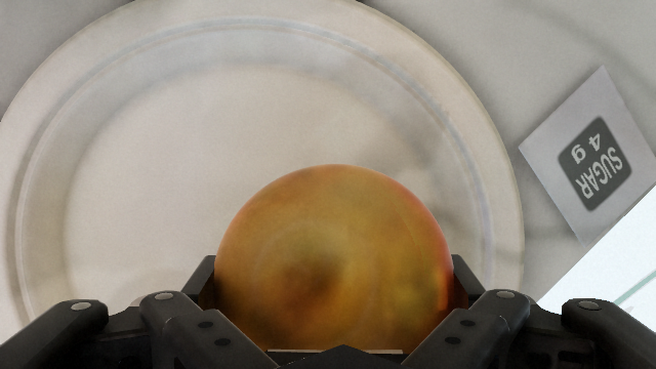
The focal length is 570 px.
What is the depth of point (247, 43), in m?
0.219
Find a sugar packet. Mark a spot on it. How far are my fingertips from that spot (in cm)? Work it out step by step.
Where the fingertips would meet: at (332, 276), depth ~ 19.6 cm
Sugar packet: at (567, 155), depth ~ 23.2 cm
Ahead = object depth - fingertip depth = 23.2 - 19.6 = 3.6 cm
Right of the fingertips ~ 9.6 cm
Down from the fingertips ~ -4.4 cm
Straight-line distance = sqrt(ahead**2 + right**2 + down**2) = sqrt(3.6**2 + 9.6**2 + (-4.4)**2) = 11.2 cm
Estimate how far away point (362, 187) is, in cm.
16.0
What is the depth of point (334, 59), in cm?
22.0
